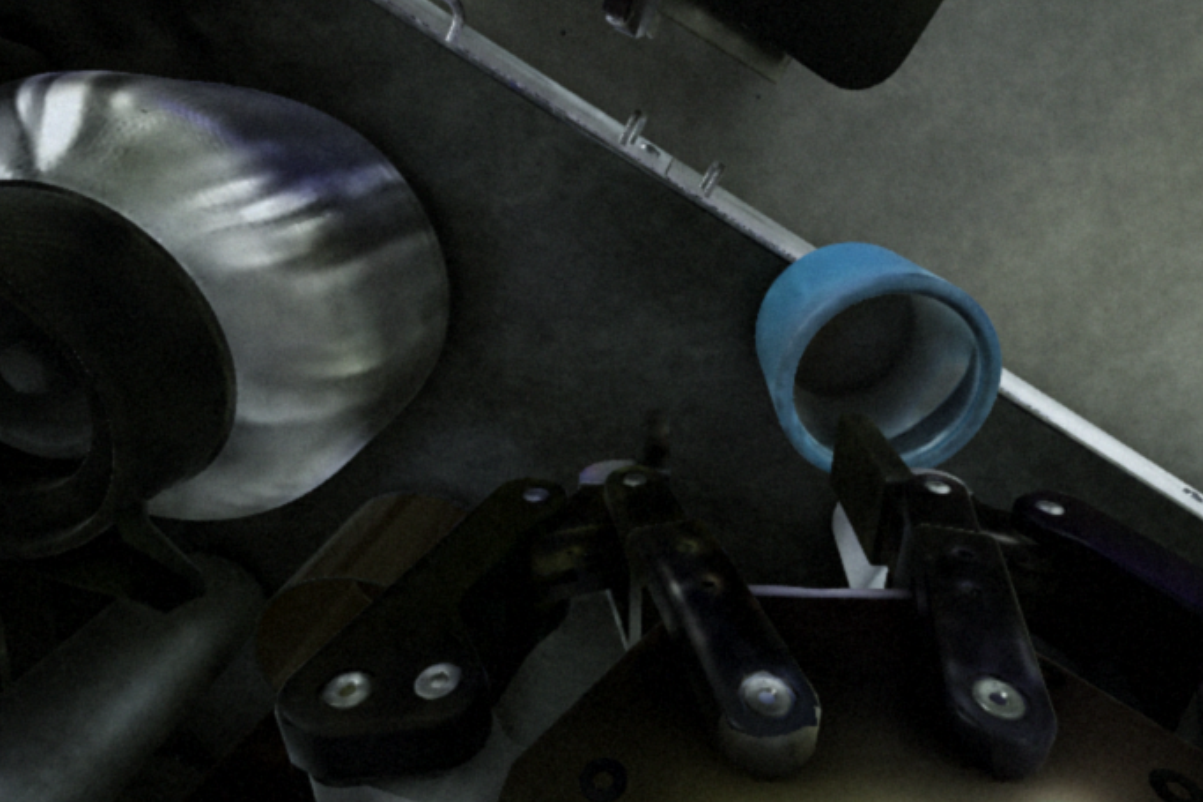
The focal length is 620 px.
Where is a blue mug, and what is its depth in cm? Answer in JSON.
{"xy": [863, 328], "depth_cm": 30.4}
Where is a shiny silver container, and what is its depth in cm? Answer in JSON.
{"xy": [180, 201], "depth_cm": 18.6}
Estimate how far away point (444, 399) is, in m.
0.336
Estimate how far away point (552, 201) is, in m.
0.292
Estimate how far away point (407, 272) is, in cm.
25.5
